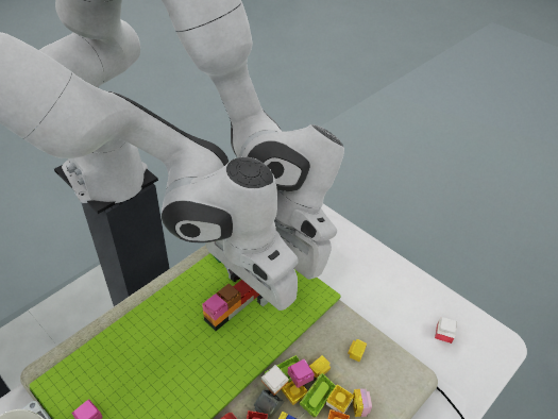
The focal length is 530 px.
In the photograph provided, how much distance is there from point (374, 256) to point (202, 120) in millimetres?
1736

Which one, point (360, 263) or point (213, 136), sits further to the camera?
point (213, 136)

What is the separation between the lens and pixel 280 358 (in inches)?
36.42

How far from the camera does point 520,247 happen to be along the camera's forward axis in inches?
85.36

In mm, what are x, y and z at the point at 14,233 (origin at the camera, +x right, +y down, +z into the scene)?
(-1069, 96, 2105)

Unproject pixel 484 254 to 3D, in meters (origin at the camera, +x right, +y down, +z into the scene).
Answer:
(0.811, 0.179, 2.132)

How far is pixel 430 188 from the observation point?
2394mm

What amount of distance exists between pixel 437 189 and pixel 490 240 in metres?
0.334

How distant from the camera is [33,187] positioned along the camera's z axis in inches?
90.38

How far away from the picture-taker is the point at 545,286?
2033mm

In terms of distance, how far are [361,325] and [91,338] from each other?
48.7 centimetres

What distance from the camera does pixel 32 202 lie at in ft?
7.321

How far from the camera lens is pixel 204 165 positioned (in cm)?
83.7

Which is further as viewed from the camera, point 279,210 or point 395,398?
point 279,210

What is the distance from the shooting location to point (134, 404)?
2.774 feet

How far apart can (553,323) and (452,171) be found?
82.7 cm

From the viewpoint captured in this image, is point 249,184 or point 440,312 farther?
point 440,312
